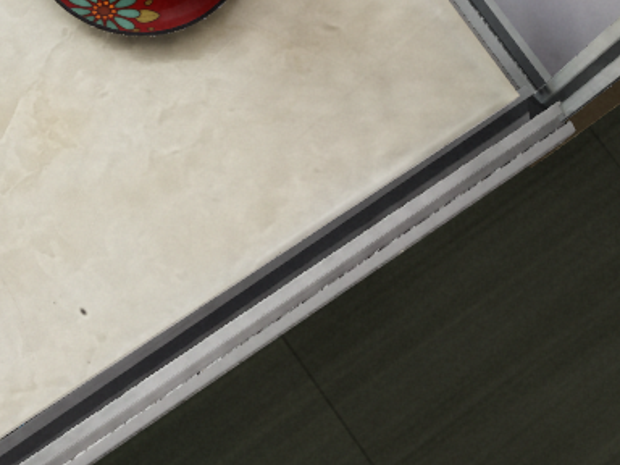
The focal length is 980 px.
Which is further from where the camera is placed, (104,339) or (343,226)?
(343,226)

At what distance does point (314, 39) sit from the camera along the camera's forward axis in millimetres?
726

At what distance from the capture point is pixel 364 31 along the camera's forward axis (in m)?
0.734

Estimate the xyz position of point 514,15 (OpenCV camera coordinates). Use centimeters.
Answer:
(16.3, -17.4, 80.1)

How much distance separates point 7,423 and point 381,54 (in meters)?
0.375

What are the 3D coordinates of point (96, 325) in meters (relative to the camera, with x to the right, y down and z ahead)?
(-0.145, 0.063, 0.655)

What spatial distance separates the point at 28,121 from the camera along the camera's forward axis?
67.7cm

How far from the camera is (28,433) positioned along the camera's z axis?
0.667 metres

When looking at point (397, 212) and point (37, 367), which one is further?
point (397, 212)

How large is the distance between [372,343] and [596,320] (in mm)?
352

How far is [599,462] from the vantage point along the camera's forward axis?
4.852 feet

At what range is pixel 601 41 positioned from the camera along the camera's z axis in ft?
2.218

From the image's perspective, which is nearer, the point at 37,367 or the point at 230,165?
the point at 37,367

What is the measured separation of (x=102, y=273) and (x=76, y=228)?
0.120ft

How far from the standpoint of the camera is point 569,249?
1.545 metres

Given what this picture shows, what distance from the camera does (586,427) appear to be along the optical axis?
1487 mm

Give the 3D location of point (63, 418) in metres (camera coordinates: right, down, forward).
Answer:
(-0.173, 0.131, 0.673)

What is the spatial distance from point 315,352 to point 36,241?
82.6 centimetres

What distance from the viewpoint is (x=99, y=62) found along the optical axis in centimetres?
69.5

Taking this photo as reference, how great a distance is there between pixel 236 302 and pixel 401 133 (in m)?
0.172

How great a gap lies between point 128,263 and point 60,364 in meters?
0.082
